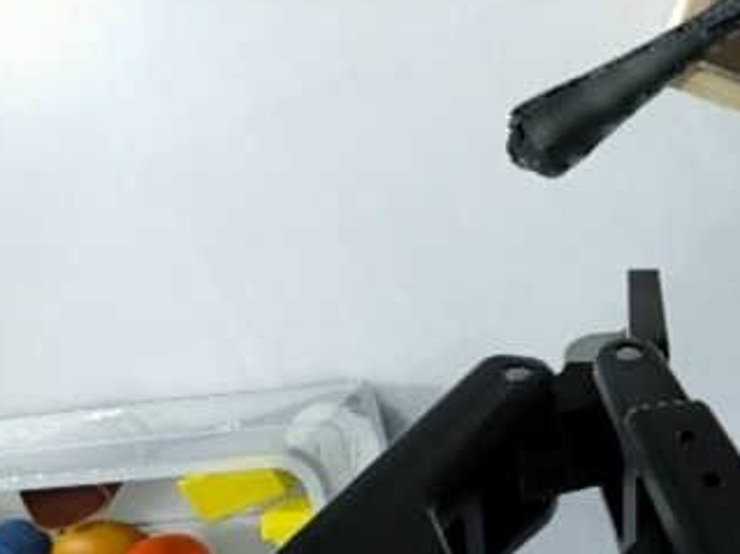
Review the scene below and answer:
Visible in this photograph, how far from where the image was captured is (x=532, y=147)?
0.727 ft

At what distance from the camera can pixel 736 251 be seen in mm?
343

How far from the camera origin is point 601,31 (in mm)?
337

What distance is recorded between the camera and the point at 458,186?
1.274ft

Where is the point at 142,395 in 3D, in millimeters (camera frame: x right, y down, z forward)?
(-110, 66, 496)

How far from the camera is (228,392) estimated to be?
476 mm

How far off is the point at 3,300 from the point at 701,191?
0.386m

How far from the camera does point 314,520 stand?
3.74 inches

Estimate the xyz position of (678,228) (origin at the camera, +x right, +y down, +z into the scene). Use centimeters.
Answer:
(15.9, -2.5, 35.1)

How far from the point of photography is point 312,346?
448 mm

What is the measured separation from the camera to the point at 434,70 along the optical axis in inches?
14.72

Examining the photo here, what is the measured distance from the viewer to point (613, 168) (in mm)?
355

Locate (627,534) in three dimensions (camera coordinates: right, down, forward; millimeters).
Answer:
(38, 38, 103)
